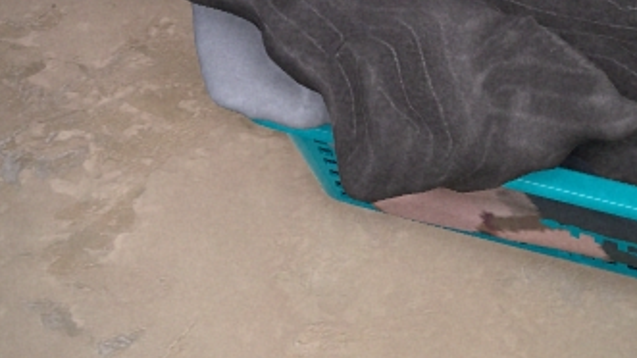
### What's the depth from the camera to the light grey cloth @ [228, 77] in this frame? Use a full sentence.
From the lens, the light grey cloth @ [228, 77] is about 83.3 cm away.

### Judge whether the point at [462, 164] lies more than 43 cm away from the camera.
yes

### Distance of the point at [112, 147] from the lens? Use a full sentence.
The distance between the lens and the point at [112, 147] is 99.2 cm.

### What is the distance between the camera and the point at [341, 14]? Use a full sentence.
The point at [341, 14] is at a depth of 81.8 cm.

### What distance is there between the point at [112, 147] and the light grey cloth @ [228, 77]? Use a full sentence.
The real-world distance between the point at [112, 147] and the light grey cloth @ [228, 77] is approximately 17.9 cm.

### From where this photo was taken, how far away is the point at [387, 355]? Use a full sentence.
The picture puts the point at [387, 355] at a depth of 88.2 cm.

